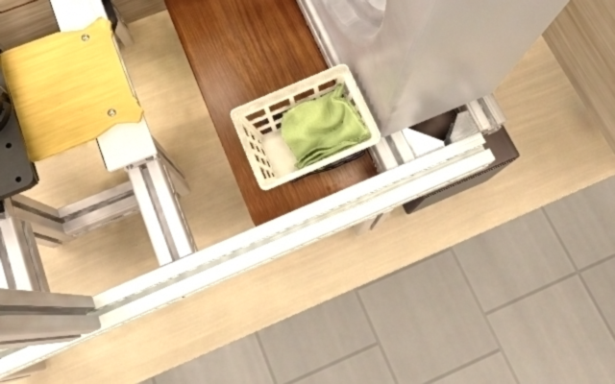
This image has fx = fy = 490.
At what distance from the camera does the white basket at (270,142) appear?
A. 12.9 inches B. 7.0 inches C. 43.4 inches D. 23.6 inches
D.
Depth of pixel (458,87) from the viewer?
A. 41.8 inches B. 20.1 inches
B.
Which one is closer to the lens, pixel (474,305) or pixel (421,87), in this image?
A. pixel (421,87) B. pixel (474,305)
A.
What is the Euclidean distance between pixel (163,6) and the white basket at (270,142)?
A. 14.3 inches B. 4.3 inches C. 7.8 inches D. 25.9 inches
A.
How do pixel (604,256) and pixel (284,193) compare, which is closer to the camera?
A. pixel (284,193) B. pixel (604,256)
A.
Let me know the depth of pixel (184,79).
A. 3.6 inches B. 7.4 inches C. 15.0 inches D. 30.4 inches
D.
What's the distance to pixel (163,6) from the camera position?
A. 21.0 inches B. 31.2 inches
B.
